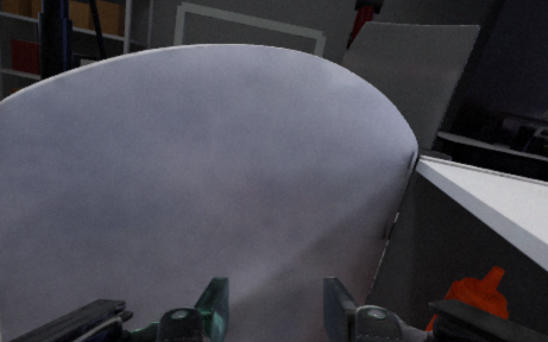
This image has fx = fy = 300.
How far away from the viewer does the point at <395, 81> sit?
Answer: The point at <395, 81> lies at roughly 1.073 meters from the camera.
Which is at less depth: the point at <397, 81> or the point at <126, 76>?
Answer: Of the point at <126, 76> and the point at <397, 81>, the one nearer the lens is the point at <126, 76>.
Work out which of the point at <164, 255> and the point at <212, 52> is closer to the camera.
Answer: In the depth comparison of the point at <164, 255> and the point at <212, 52>, the closer one is the point at <212, 52>.
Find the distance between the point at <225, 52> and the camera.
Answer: The camera sees the point at <225, 52> at a depth of 0.133 meters.
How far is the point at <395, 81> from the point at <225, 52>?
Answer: The Euclidean distance from the point at <395, 81> to the point at <225, 52> measures 1.074 meters.
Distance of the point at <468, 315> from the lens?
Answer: The point at <468, 315> has a depth from the camera of 0.079 meters.
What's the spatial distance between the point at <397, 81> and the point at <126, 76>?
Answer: A string stretched from the point at <397, 81> to the point at <126, 76> would measure 1.106 meters.
